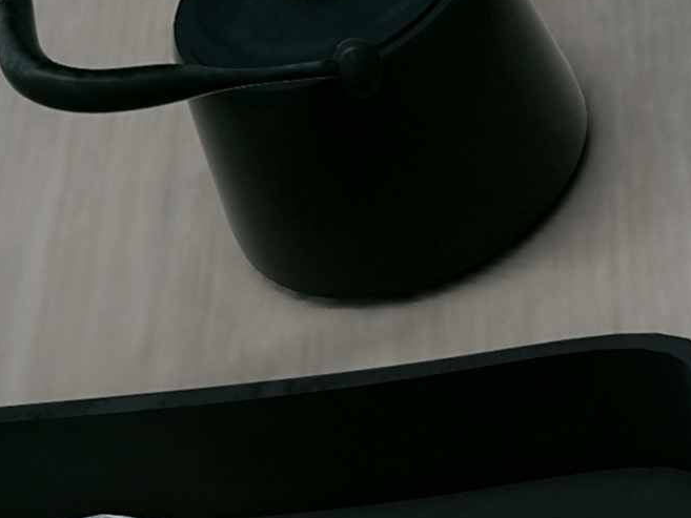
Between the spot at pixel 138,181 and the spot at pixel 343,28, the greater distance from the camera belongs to the spot at pixel 138,181.
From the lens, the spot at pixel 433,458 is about 541 mm away.
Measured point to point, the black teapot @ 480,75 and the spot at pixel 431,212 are 34 mm apart.
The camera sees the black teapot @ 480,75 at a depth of 577 mm.
